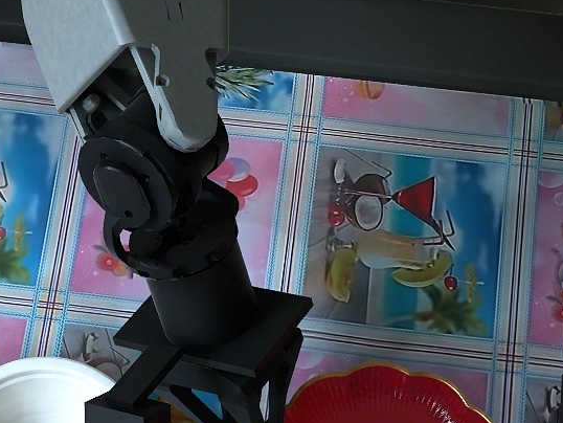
* **camera range to the spot at pixel (216, 129):** 91cm
* **camera range to the spot at pixel (321, 376):** 109cm
* **camera range to the spot at pixel (155, 29):** 91cm
* **camera range to the spot at pixel (159, 217):** 92cm
* **camera range to the spot at pixel (242, 271):** 98cm
* **camera range to the spot at pixel (239, 393):** 98cm
* **depth of the spot at pixel (124, 254):** 94cm
* **the spot at pixel (242, 271) distance from the spot at pixel (321, 376):** 14cm
